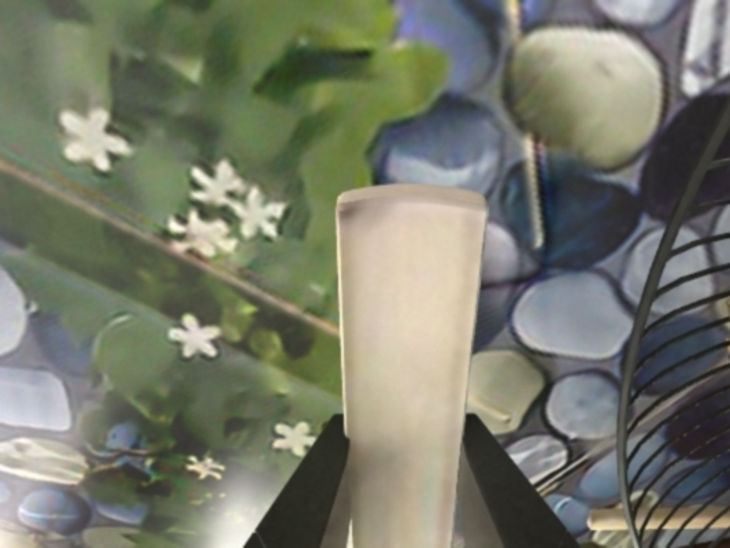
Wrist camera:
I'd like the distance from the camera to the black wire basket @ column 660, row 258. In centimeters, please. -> around 13.2 cm
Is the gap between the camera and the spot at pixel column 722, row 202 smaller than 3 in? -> no
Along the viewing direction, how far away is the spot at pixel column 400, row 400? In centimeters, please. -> around 10.6 cm
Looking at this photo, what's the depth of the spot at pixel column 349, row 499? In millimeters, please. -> around 108 mm
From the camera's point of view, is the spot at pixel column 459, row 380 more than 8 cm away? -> yes
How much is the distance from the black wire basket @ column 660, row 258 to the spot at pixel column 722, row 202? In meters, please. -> around 0.032 m
